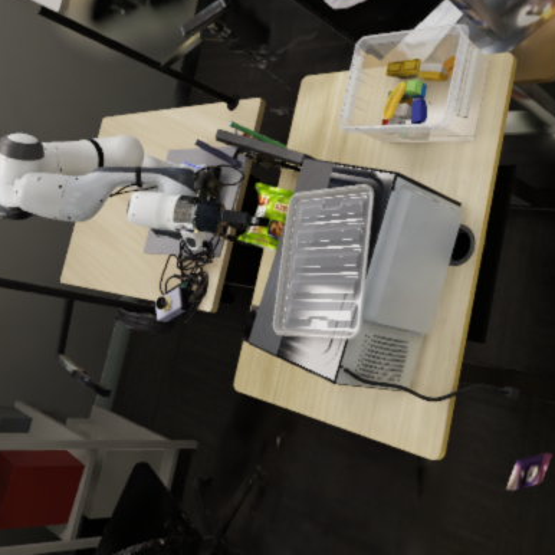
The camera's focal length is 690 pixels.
<question>Along whichever side is longest, how long is the clear plastic storage box lid at (x=334, y=279)? Tell me briefly.</question>
<answer>Looks like 1.0 feet.</answer>
<question>Compute the depth of the emergency stop switch at (x=179, y=296) in camera coordinates. Tell me briefly.</question>
<answer>The camera is 7.1 feet from the emergency stop switch at (x=179, y=296).</answer>
<question>dist the clear plastic storage box lid at (x=334, y=279) to the microwave at (x=384, y=348)? Tell me briefly.</question>
<answer>It's about 0.6 feet.</answer>
